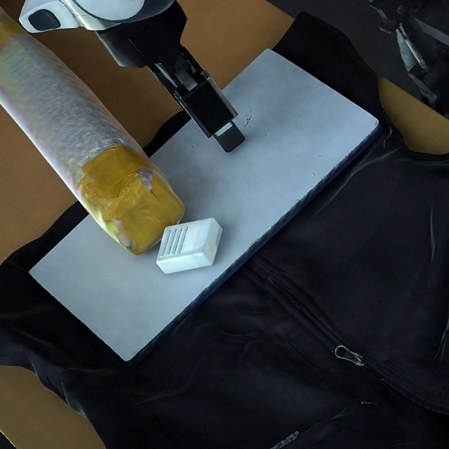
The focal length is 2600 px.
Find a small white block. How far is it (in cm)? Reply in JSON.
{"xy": [180, 245], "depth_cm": 221.7}
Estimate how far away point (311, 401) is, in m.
2.02
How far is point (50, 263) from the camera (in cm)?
233.1
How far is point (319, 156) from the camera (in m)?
2.23
